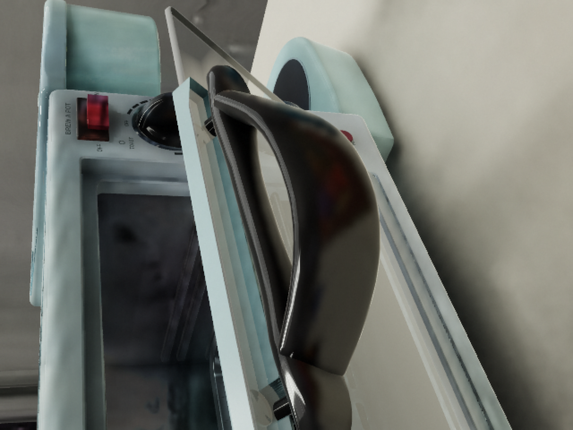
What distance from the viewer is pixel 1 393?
1.83 metres

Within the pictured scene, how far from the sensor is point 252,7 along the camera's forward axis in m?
1.17

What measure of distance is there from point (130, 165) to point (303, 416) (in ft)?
0.68

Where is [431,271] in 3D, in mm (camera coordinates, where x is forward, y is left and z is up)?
(316, -67, -26)

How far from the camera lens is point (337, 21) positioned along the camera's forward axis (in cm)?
51.0

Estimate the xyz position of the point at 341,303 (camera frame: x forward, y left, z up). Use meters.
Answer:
(0.152, -0.012, -0.020)

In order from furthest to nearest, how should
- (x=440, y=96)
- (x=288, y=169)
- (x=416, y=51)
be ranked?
(x=416, y=51), (x=440, y=96), (x=288, y=169)

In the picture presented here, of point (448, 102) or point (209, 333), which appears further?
point (209, 333)

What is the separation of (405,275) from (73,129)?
0.17 metres

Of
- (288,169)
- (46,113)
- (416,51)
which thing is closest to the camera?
(288,169)

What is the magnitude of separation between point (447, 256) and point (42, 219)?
231 millimetres

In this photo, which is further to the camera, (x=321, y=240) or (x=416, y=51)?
(x=416, y=51)

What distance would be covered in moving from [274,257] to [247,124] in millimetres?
54

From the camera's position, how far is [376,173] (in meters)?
0.36

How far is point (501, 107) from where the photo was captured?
1.059ft

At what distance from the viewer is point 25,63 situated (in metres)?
1.19

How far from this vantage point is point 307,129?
7.10 inches

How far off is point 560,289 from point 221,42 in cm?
101.5

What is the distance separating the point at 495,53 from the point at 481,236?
0.291ft

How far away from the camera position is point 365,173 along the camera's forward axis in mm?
174

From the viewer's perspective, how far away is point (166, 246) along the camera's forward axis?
0.36m

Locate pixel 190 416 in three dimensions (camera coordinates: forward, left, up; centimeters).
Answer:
(41.9, 5.9, -12.4)

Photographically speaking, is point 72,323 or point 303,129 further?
point 72,323
